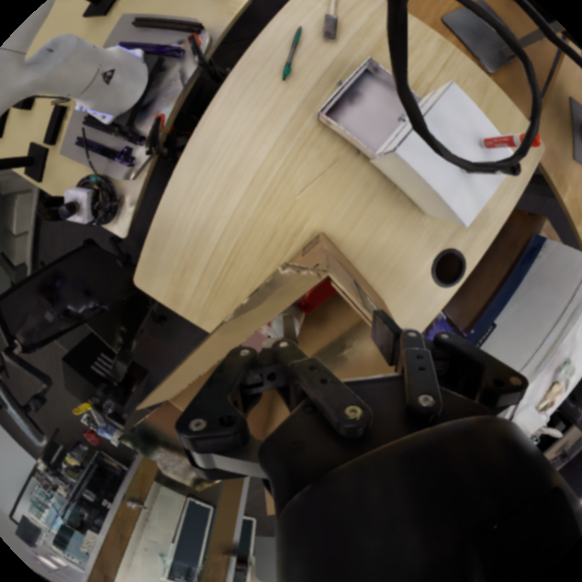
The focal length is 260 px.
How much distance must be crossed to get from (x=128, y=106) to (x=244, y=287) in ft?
1.603

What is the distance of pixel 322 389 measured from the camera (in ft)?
0.274

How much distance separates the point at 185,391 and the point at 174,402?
0.035 meters

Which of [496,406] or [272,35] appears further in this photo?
[272,35]

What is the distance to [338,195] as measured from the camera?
479 mm

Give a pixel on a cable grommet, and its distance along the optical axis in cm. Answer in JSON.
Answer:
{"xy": [455, 277], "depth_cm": 52.9}

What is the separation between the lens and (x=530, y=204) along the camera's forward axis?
3.602 ft

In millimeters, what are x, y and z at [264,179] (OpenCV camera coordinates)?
(-51, -217, 477)

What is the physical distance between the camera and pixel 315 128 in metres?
0.430

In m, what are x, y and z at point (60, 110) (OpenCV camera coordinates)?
(-0.633, -0.495, 0.391)

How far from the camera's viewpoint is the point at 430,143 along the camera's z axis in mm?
71

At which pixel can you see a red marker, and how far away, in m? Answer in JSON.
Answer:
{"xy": [503, 143], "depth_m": 0.220}

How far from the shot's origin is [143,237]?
138.7 centimetres

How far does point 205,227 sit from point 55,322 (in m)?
0.675

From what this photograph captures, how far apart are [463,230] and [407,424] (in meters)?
0.558

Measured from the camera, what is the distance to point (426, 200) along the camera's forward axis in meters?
0.388

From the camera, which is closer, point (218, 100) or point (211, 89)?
point (218, 100)

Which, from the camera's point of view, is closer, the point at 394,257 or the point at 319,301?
the point at 319,301

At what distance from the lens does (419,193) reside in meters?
0.386
